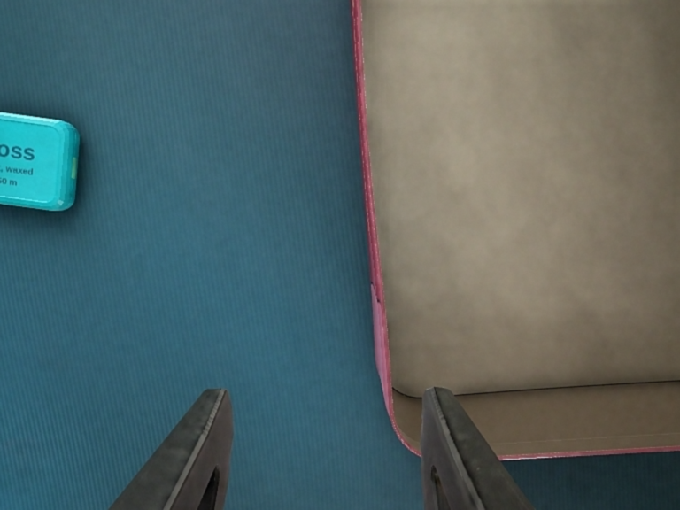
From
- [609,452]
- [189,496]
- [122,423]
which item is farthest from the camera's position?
[122,423]

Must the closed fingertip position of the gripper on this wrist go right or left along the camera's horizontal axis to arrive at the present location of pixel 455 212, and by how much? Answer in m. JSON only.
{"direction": "right", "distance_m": 0.058}

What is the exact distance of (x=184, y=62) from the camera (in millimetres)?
215

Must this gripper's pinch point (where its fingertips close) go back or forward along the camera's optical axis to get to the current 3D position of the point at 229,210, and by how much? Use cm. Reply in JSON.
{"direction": "forward", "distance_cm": 11.9}

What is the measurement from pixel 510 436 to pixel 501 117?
140 millimetres

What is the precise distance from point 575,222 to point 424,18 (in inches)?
4.67

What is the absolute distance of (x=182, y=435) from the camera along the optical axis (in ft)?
0.265

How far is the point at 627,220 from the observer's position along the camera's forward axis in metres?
0.216

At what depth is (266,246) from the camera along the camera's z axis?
221mm

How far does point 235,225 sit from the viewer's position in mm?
221

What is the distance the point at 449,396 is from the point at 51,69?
231 millimetres

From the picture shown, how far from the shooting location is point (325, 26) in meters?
0.212

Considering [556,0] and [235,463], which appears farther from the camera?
[235,463]

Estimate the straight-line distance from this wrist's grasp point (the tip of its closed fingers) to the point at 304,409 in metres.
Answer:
0.135

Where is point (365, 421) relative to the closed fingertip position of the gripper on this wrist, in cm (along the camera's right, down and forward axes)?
(1.5, 5.0, 12.7)

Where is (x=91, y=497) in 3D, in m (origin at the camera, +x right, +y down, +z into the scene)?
(-0.127, 0.124, 0.234)

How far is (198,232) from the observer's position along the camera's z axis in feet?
0.726

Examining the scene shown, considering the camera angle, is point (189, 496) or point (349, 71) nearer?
point (189, 496)

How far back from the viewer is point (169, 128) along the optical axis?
217mm

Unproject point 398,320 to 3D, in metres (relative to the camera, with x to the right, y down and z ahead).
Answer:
(0.029, 0.032, 0.222)

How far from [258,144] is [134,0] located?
0.087m

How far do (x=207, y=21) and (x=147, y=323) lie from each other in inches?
5.79

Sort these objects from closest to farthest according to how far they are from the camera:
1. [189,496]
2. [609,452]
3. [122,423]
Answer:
[189,496]
[609,452]
[122,423]

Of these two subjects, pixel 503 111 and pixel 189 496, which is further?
pixel 503 111

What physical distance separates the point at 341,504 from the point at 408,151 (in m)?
0.179

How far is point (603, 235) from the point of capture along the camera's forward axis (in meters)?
0.217

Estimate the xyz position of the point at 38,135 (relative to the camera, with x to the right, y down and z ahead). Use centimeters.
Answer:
(-13.6, -5.4, 20.6)
